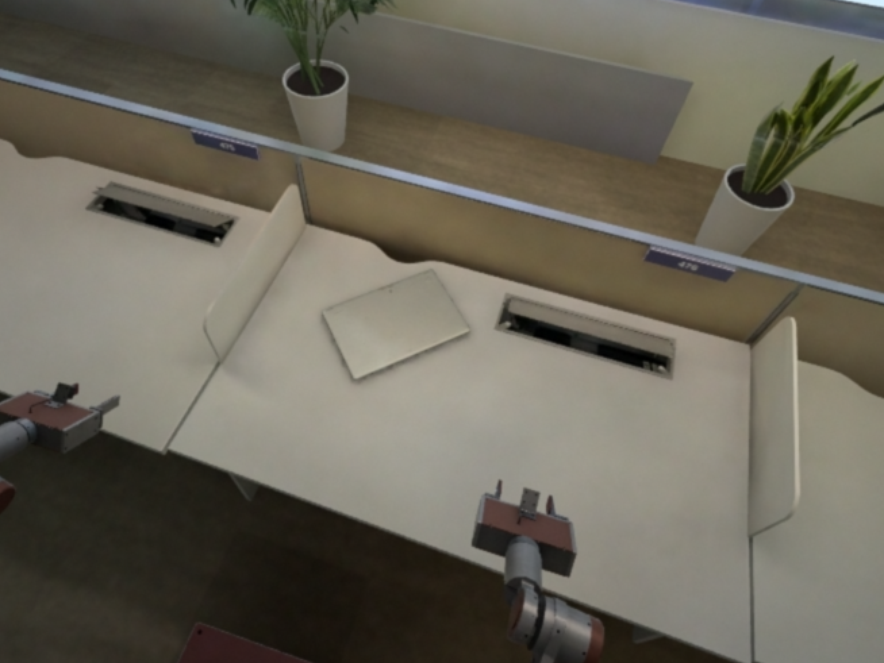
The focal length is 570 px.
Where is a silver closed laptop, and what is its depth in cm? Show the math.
Position in the image: (366, 326)
Edge pixels: (338, 345), (451, 297)
Size in pixels = √((451 − 338)² + (345 − 297)²) = 123 px
Real size ≈ 36.2 cm
Distance from the camera = focal length × real size / size in pixels = 570 × 36.2 / 123 = 167.8 cm
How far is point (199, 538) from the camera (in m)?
1.992
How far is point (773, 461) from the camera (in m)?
1.328
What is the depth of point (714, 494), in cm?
139.7
